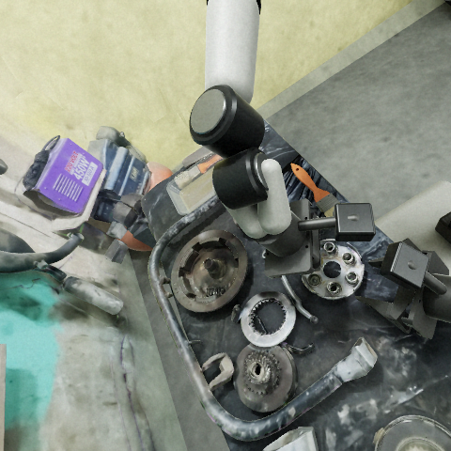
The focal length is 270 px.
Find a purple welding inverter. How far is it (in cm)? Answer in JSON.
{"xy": [63, 180], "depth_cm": 108.1}
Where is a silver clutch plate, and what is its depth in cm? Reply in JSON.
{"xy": [323, 291], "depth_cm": 46.1}
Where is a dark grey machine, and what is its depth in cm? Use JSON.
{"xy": [132, 217], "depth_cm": 114.4}
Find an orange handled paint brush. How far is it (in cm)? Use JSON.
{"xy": [320, 199], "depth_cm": 53.3}
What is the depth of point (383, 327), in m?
0.41
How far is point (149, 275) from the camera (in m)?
0.54
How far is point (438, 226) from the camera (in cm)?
94.4
